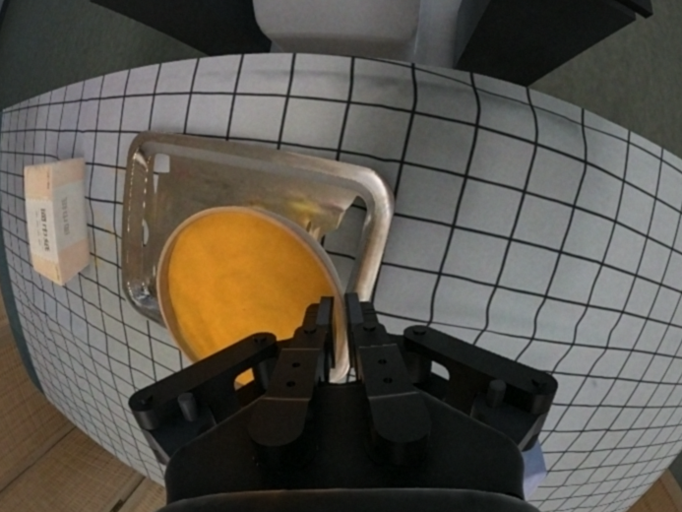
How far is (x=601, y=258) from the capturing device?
20.0 centimetres

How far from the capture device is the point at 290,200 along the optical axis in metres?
0.236

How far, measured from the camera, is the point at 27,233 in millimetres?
334

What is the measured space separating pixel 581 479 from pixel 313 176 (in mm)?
526

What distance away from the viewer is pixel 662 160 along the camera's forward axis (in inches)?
6.41

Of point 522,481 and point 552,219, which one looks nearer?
point 522,481

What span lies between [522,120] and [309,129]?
16.2cm

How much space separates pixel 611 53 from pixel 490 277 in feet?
3.874

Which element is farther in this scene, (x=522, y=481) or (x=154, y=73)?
(x=154, y=73)

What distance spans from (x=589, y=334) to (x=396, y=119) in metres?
0.259

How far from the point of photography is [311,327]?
0.114m

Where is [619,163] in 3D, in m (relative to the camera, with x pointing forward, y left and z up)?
(0.177, -0.233, 0.075)

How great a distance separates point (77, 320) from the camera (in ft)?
1.132

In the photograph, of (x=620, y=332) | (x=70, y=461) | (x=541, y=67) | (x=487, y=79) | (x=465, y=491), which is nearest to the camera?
(x=465, y=491)

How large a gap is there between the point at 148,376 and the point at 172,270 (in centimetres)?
27.3

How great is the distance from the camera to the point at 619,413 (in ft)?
0.760

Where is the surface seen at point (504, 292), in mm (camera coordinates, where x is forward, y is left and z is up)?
(225, -131, -30)

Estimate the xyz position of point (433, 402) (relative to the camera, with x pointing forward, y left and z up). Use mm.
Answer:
(73, -24, -39)

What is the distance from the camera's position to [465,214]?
0.707 ft

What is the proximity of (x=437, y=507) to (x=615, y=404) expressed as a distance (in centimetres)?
39.8

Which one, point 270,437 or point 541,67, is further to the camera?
point 541,67

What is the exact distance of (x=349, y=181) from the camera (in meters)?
0.212

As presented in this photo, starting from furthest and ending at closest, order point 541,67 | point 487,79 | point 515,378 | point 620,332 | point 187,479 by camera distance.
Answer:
point 541,67, point 620,332, point 487,79, point 515,378, point 187,479
